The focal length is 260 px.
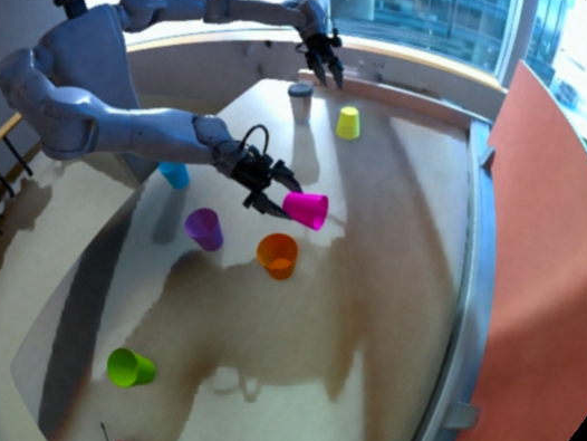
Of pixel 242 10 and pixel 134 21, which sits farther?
pixel 242 10

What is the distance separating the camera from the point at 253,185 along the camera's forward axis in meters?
0.526

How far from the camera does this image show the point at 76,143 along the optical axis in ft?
1.002

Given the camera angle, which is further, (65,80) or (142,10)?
(142,10)

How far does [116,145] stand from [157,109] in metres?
0.112

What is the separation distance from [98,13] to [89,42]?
8.1 cm

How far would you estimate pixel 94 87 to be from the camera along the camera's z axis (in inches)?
17.67

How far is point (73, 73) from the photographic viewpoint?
0.375 metres

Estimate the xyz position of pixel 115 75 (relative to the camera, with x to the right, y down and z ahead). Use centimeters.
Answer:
(-46.9, -38.2, 48.8)

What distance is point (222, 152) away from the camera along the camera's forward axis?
50.2cm

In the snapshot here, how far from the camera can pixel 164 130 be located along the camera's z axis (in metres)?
0.408

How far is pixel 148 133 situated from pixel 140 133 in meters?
0.017

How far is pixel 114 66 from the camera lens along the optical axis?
1.545 feet

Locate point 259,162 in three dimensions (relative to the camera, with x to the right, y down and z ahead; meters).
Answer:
(-0.066, -0.113, 0.488)

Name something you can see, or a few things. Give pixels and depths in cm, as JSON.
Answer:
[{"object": "orange plastic cup", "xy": [270, 249], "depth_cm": 52.0}, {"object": "green plastic cup", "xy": [122, 360], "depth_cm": 37.4}, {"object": "pink plastic cup", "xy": [307, 205], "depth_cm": 51.5}, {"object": "purple plastic cup", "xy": [204, 223], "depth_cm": 56.9}, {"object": "yellow plastic cup", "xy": [349, 122], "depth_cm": 72.8}, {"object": "coffee cup", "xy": [300, 109], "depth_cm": 77.4}]

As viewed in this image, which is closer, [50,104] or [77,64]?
[50,104]

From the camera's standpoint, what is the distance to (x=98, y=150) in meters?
0.341

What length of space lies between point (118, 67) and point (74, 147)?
351 mm
